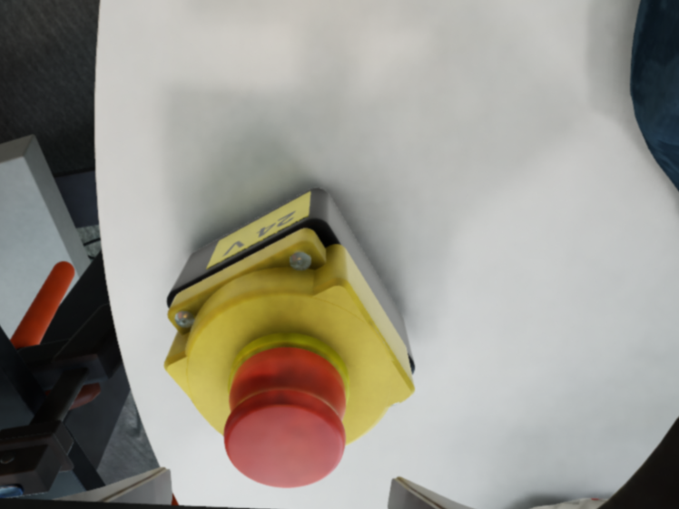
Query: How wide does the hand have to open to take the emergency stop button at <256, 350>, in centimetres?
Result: ~8.6 cm
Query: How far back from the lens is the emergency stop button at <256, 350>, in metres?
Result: ~0.172 m
